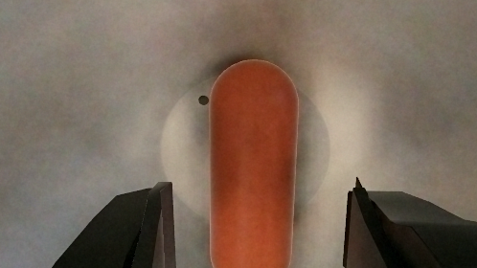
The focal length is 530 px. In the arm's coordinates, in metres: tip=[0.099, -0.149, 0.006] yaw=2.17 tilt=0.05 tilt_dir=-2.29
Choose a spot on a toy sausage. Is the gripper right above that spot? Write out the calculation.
Toy sausage: at (250, 146)
Where the gripper would land: (259, 207)
Offset right in the image ≈ -0.002 m
Offset up in the image ≈ 0.016 m
Image right, in the arm's axes = (cos(yaw), sin(yaw)) = (cos(2.17), sin(2.17)) = (-0.564, 0.826)
Image up, in the arm's axes = (-sin(yaw), cos(yaw)) = (-0.826, -0.564)
Move = offset right × image right + offset up × image up = -0.002 × (-0.564, 0.826) + 0.016 × (-0.826, -0.564) = (-0.012, -0.011) m
Target = tip + move = (0.099, -0.149) + (-0.012, -0.011) = (0.087, -0.160) m
Length of the move = √((-0.012)² + (-0.011)²) = 0.016 m
Lined up (within 0.02 m)? 0.016 < 0.02, so yes
